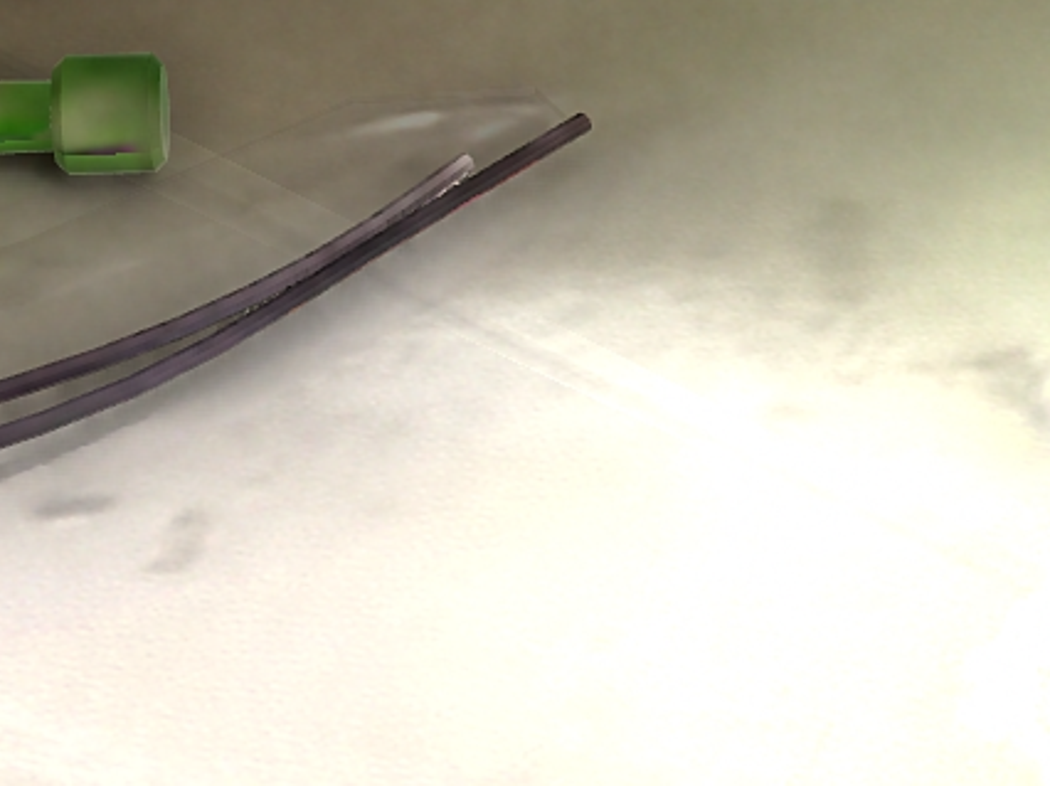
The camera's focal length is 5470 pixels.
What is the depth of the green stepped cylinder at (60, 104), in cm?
59.7
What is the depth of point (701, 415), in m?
0.595
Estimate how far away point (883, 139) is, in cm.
62.8
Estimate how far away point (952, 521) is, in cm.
58.3
